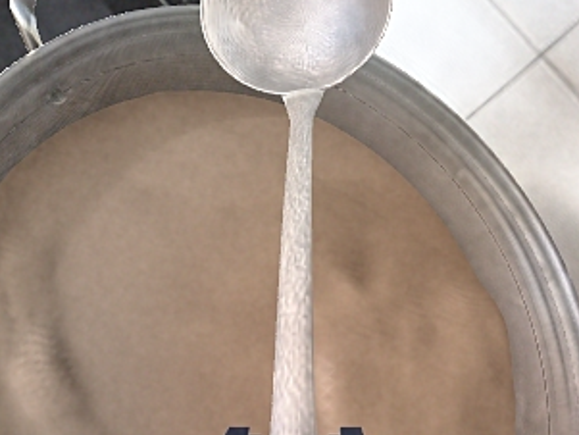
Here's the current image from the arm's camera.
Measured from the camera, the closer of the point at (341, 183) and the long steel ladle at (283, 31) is the long steel ladle at (283, 31).
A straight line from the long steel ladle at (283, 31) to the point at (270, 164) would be 84 mm long.
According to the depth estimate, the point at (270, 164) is 281 mm from the camera.
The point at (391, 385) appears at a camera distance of 246 mm.
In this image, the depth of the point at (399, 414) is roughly 241 mm.
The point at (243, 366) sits 231 mm from the camera.
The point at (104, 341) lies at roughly 215 mm from the camera.
